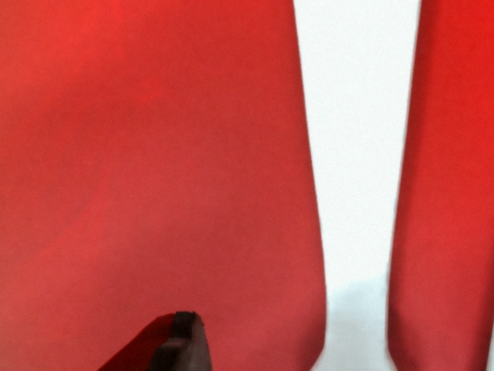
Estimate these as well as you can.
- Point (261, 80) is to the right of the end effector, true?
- No.
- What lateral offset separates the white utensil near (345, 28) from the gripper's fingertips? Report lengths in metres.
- Left by 0.002m.
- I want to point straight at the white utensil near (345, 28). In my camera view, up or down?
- Up.
